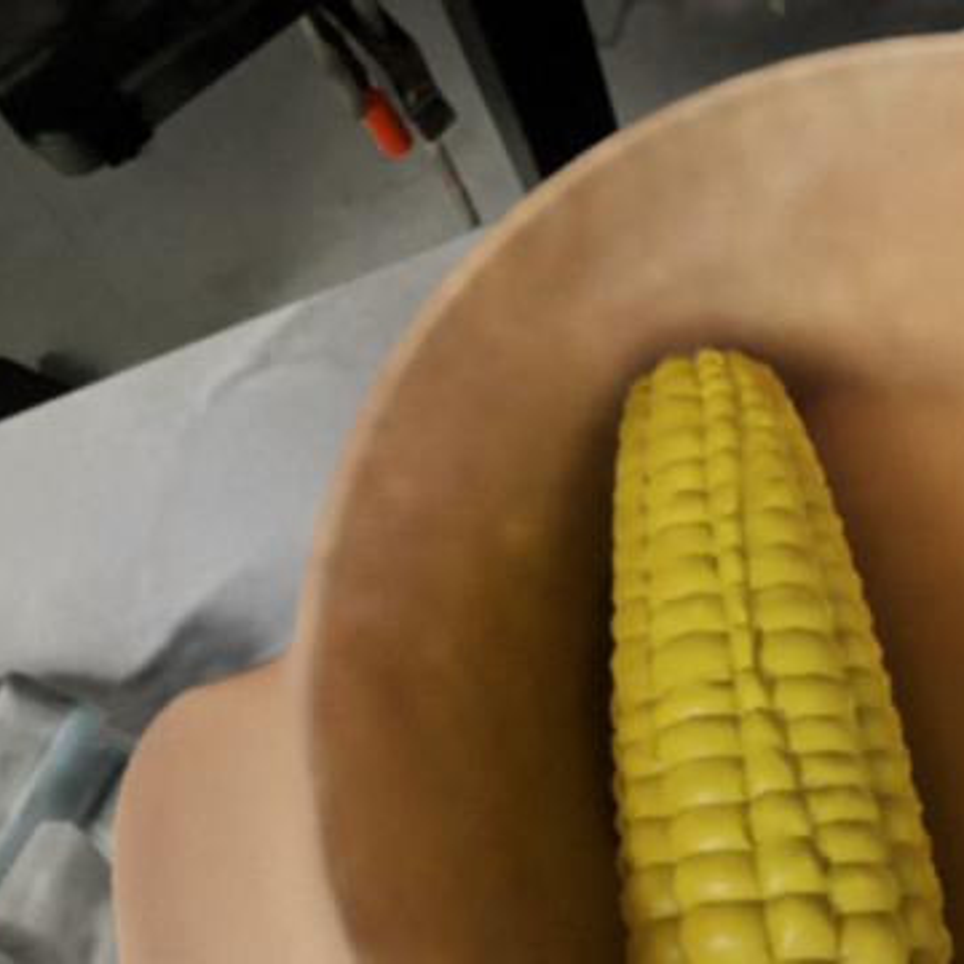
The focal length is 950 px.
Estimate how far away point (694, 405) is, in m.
0.11
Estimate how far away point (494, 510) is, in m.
0.12
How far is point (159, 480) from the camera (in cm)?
19.0
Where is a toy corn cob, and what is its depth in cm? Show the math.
Position in the image: (764, 649)
Edges: (613, 679), (880, 649)
Size in the image = √((880 − 613)² + (679 − 649)²) = 269 px
Real size ≈ 2.8 cm
Distance from the camera = focal length × real size ÷ size in the image = 950 × 2.8 ÷ 269 = 9.9 cm
